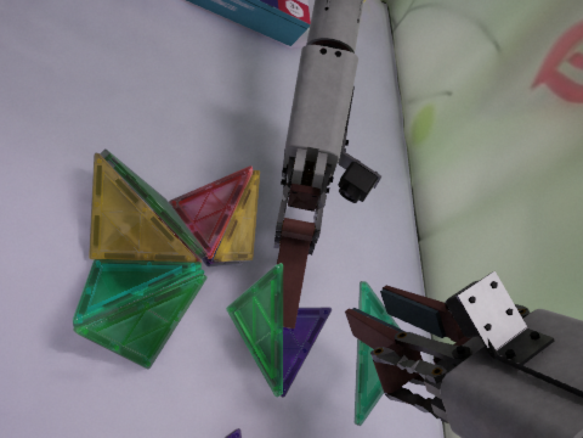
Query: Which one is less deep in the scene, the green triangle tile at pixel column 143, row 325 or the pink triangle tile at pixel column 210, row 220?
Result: The green triangle tile
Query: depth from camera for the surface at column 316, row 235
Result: Approx. 481 mm
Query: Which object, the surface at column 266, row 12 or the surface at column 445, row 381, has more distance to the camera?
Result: The surface at column 266, row 12
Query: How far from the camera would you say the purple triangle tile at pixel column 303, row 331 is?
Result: Approx. 492 mm
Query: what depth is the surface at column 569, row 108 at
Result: Approx. 628 mm
